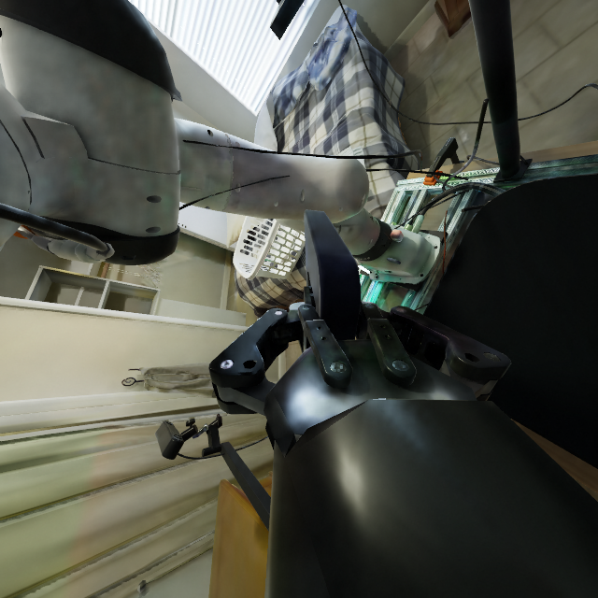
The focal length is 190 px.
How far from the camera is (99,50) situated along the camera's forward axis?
12.9 centimetres

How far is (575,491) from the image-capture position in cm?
3.0

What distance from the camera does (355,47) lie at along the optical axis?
1.138 m

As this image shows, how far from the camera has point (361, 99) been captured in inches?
41.25

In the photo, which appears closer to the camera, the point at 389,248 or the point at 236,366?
the point at 236,366

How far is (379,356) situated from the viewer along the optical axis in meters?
0.085

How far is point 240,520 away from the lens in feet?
2.531

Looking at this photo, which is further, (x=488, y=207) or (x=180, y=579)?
(x=180, y=579)

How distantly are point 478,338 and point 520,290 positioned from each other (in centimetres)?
9.2

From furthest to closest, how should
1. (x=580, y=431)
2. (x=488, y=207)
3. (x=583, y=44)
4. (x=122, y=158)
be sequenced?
(x=583, y=44) → (x=488, y=207) → (x=580, y=431) → (x=122, y=158)

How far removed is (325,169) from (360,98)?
1170mm

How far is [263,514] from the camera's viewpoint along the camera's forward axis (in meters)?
0.336

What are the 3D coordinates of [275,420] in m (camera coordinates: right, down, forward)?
(-0.008, 0.042, 0.067)

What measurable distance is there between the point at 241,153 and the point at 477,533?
0.364m

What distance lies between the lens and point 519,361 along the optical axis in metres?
0.283

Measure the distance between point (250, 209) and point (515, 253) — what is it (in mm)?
433

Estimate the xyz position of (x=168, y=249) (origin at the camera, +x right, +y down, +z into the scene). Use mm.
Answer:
(-158, -59, 236)
